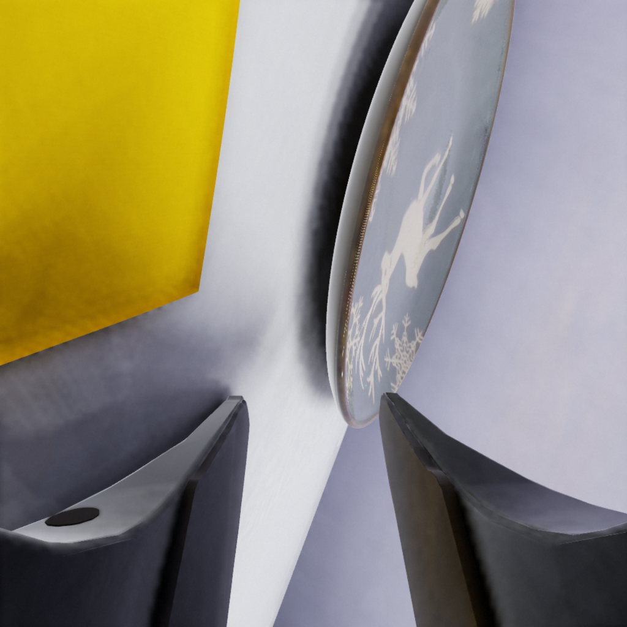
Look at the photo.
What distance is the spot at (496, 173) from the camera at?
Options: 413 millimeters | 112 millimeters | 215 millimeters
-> 413 millimeters
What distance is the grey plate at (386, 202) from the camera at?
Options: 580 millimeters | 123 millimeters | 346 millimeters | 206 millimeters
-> 206 millimeters
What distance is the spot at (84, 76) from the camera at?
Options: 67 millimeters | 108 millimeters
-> 67 millimeters
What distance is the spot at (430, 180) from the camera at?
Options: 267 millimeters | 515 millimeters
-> 267 millimeters
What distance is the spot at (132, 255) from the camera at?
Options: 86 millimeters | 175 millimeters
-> 86 millimeters
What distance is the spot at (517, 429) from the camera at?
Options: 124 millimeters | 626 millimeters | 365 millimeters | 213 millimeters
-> 365 millimeters
